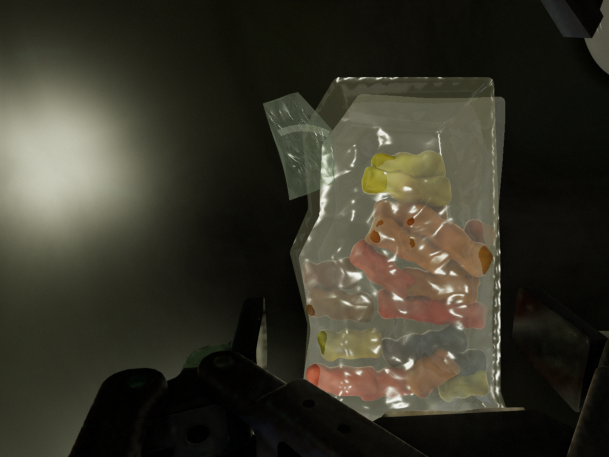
Input: Give me the in-plane correction for aiming the gripper at the spot at (135, 32).
1) 4.1 in left, 4.0 in down
2) 4.1 in left, 4.0 in up
3) 4.1 in right, 4.0 in down
4) 4.1 in right, 4.0 in up
Output: 2
Input: how far should the hand go to the side and up or down to be in front of the spot at (191, 133)
1) 3.1 in left, 2.3 in down
2) 3.1 in right, 2.3 in down
3) 3.1 in right, 2.3 in up
4) 3.1 in left, 2.3 in up
Output: 4
Input: How far must the end effector travel sideways and vertically to aim directly at the spot at (240, 37)?
1) 2.2 in left, 3.9 in up
2) 2.2 in left, 3.9 in down
3) 2.2 in right, 3.9 in up
4) 2.2 in right, 3.9 in down
Output: 1
Input: How far does the hand have to reach forward to get level with the spot at (191, 133)?
1) 2.3 in
2) 3.9 in
Output: 1
Input: In the approach direction, what's the distance between the fingertips and the spot at (240, 37)?
1) 4.8 in
2) 12.6 in
3) 3.0 in
4) 7.8 in
Output: 3
Input: Give the along-axis distance from the fingertip plane to the spot at (135, 32).
1) 1.8 in
2) 3.0 in
Output: 2
